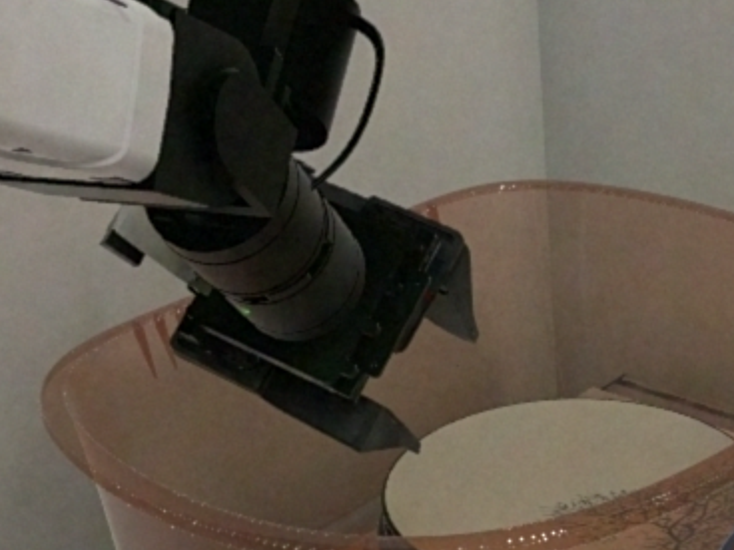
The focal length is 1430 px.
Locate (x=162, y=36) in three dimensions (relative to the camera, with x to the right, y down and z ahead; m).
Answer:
(-0.062, -0.072, 0.433)

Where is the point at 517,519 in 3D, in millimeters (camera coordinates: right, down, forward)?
(85, 137, 802)

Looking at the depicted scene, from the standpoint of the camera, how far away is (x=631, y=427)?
0.873 meters

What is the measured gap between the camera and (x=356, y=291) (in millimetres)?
604

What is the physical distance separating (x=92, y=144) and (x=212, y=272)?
13.2cm

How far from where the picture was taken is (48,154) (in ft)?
1.331

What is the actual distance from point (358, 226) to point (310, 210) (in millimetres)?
81

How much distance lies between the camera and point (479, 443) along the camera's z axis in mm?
872

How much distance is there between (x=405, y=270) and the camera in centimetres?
61.4

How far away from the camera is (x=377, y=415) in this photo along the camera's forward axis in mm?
620

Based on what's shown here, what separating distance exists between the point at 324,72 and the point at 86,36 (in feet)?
0.501

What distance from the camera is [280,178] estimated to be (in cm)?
49.6

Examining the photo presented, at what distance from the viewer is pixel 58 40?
0.398 m

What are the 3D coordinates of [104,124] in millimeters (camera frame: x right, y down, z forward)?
(-76, -44, 415)

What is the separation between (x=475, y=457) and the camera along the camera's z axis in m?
0.861
